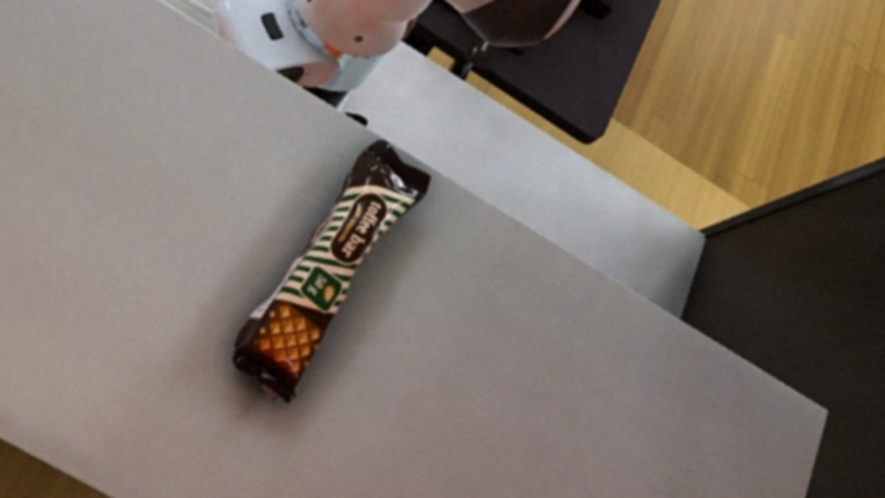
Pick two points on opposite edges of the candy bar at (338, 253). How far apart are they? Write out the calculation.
True size ≈ 12.5 cm
Opposite edges: (257, 379), (400, 158)
Apparent size = √((400 − 257)² + (379 − 158)²) = 263 px
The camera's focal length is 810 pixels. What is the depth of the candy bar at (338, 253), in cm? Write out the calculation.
Distance from the camera = focal length × true size ÷ apparent size = 810 × 12.5 ÷ 263 = 38.5 cm
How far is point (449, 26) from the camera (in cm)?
108.7
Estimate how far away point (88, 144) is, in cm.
37.6
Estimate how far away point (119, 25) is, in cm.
39.5
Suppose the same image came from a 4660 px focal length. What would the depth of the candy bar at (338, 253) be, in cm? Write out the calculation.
Distance from the camera = focal length × true size ÷ apparent size = 4660 × 12.5 ÷ 263 = 221.5 cm
